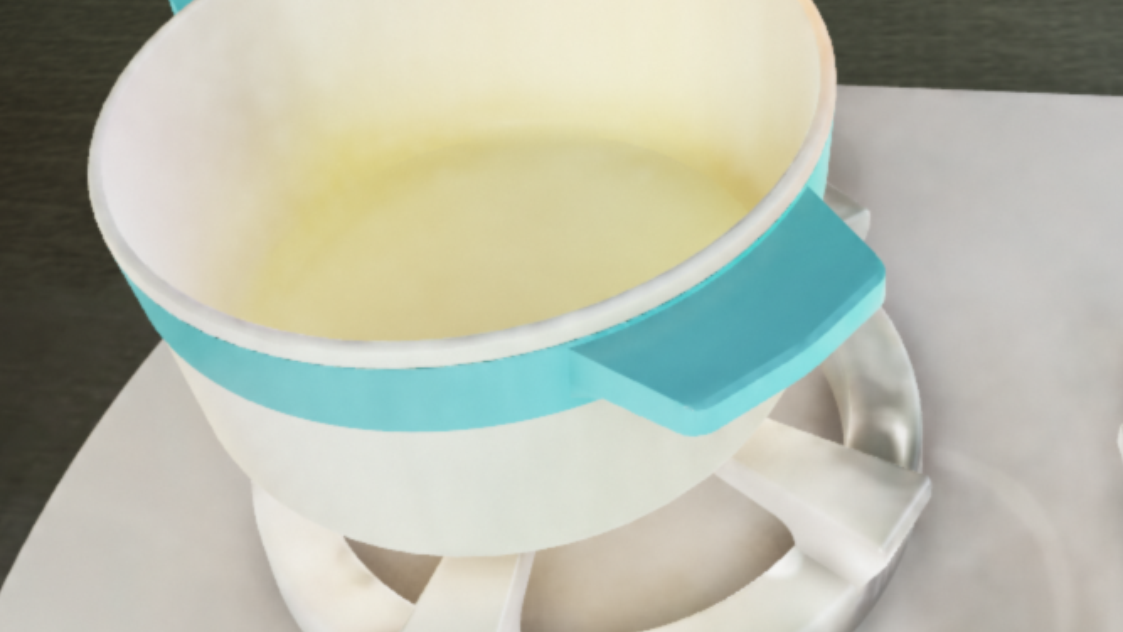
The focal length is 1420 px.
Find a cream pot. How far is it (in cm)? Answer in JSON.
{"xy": [617, 277], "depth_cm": 28.2}
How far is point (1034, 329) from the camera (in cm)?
29.5
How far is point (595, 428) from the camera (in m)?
0.211
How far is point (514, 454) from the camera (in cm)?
21.1
